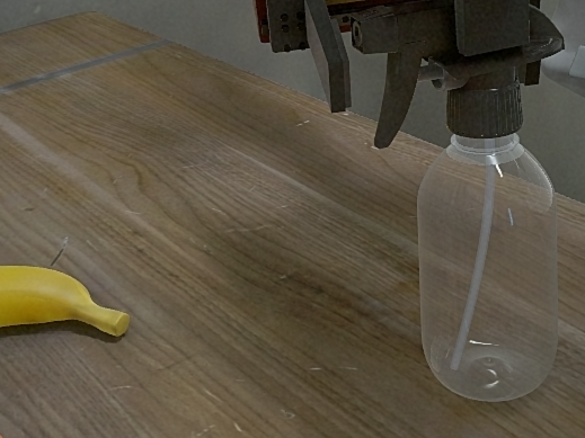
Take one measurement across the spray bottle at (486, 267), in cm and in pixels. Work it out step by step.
Physical size ≈ 5.9 cm
Edges: (419, 269), (556, 266)
Apparent size = sqrt((556 - 419)^2 + (269 - 266)^2) = 137 px
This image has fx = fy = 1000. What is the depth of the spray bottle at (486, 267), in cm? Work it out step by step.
Depth = focal length * physical size / apparent size = 1000 * 5.9 / 137 = 43.1 cm
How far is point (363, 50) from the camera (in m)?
0.395
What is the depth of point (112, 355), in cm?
52.8
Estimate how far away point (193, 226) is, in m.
0.657
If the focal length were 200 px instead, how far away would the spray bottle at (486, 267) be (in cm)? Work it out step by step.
Depth = focal length * physical size / apparent size = 200 * 5.9 / 137 = 8.6 cm
